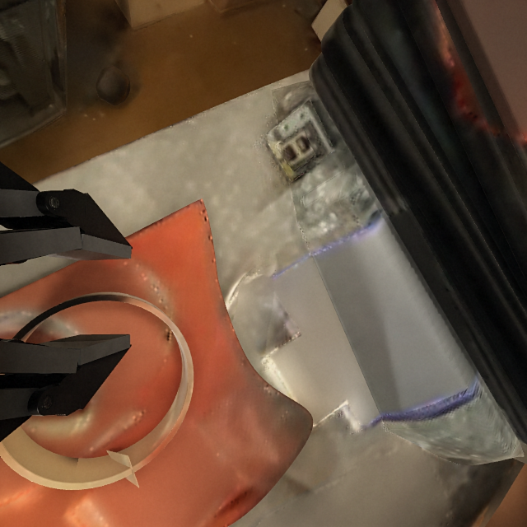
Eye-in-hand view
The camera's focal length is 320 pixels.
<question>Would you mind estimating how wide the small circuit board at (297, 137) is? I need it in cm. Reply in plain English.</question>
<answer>From the image, the width of the small circuit board at (297, 137) is estimated at 4.2 cm.</answer>
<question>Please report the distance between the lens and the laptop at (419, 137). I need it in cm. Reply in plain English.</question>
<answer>The depth of the laptop at (419, 137) is 18.5 cm.</answer>
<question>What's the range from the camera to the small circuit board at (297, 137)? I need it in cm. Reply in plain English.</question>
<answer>The camera depth at the small circuit board at (297, 137) is 24.1 cm.</answer>
